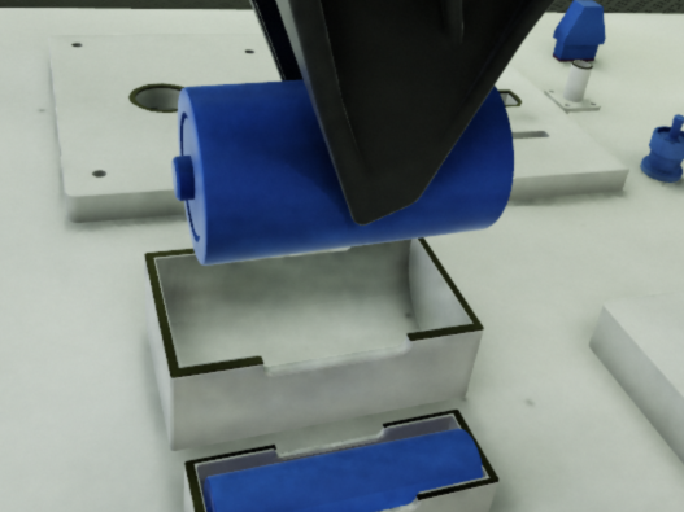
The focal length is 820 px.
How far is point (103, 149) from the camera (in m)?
0.235
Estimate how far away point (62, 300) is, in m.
0.193
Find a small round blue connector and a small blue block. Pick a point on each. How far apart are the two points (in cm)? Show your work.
Small round blue connector: at (665, 162), depth ≈ 28.3 cm
Small blue block: at (589, 22), depth ≈ 36.2 cm
Offset across the image ≈ 6.8 cm
Depth offset = 36.2 − 28.3 = 7.9 cm
Distance = √(offset across the image² + depth offset²) = √(6.8² + 7.9²) = 10.4 cm
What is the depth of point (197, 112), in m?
0.136
